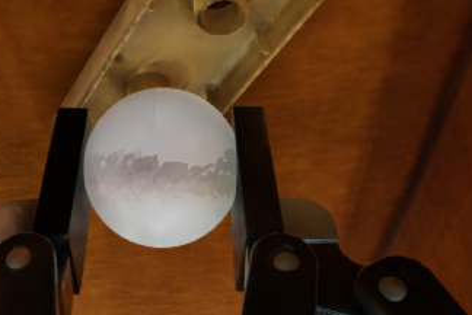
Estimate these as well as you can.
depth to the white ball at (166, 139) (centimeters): 12.7
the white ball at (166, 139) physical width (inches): 1.3
